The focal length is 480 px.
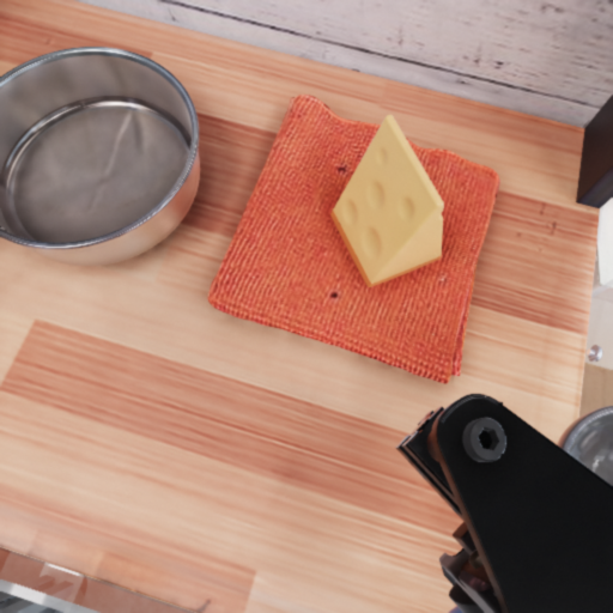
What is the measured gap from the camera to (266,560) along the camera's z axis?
170 millimetres

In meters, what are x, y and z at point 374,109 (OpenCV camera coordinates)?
(0.034, -0.099, 0.239)

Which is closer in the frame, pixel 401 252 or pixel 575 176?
pixel 401 252

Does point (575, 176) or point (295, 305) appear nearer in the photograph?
point (295, 305)

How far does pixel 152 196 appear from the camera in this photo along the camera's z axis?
21.8cm

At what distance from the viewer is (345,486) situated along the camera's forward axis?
179mm

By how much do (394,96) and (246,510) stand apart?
20.5 centimetres

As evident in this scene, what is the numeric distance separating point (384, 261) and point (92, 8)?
0.22m

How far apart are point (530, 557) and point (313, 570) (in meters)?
0.13

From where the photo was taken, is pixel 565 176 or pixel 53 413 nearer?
pixel 53 413

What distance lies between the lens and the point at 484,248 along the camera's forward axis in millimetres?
214

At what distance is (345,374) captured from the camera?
193 mm

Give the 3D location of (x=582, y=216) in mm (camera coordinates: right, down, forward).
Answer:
(128, -42, 221)

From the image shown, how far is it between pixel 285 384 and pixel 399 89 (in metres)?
0.16

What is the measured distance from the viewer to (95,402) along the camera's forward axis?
0.614 feet

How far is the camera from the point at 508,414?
0.07 meters

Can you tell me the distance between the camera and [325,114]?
219mm
